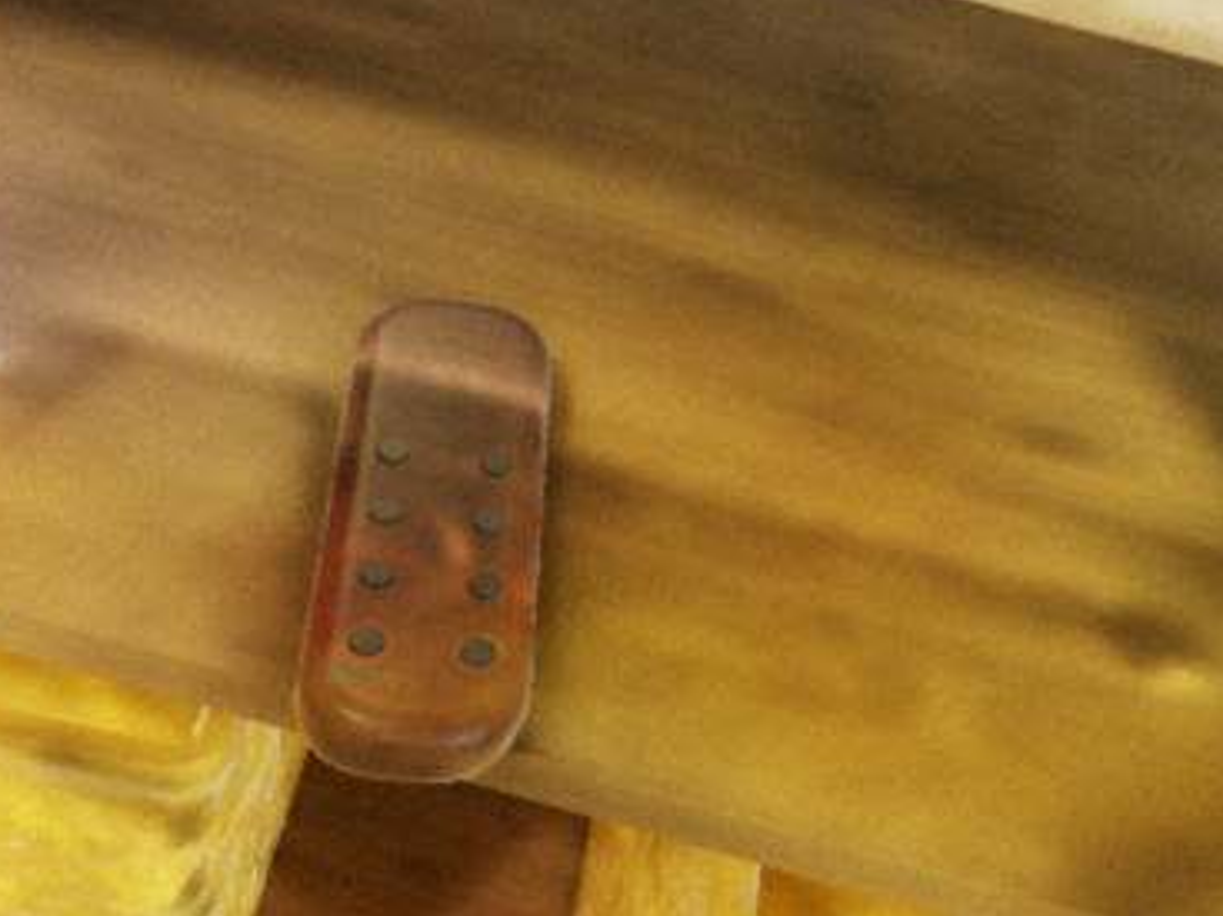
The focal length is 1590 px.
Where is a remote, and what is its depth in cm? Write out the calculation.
Position in the image: (454, 404)
Edge pixels: (323, 521), (539, 559)
Apparent span = √((539 − 323)² + (559 − 521)²) = 219 px
Real span ≈ 4.3 cm
Depth = focal length × real span / apparent span = 1590 × 4.3 / 219 = 31.2 cm
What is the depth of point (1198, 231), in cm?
44.5
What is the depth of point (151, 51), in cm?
43.3
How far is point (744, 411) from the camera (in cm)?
37.7
